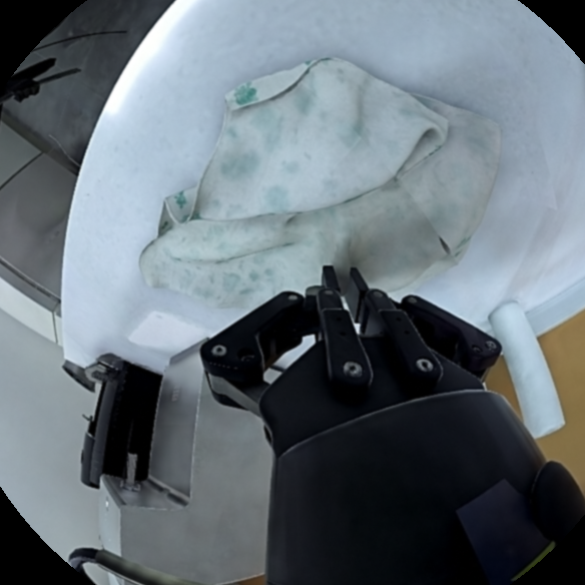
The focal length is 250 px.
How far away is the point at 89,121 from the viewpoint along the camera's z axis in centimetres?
67.9

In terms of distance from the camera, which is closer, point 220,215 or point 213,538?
point 220,215

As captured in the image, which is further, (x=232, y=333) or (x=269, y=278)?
(x=269, y=278)

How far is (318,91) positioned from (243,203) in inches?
2.92

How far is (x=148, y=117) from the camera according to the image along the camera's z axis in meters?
0.12

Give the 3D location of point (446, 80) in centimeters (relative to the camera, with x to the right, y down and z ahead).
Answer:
(9.7, -13.7, 9.6)

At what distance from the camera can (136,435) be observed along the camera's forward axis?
0.42 m

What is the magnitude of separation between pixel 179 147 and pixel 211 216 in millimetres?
67

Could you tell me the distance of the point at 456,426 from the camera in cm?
3.1

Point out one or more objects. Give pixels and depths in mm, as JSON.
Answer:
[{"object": "white paper towel roll", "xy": [516, 337], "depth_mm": 259}]

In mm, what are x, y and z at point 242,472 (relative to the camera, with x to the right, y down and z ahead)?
(-72, 253, 283)

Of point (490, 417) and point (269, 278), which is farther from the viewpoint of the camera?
point (269, 278)

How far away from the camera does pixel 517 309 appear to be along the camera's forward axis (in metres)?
0.28

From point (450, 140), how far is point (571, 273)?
39.9 cm

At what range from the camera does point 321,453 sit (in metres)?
0.04

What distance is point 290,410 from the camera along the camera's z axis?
0.213 feet

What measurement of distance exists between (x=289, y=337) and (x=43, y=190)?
1312 mm

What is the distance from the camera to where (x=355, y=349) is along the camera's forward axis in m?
0.08
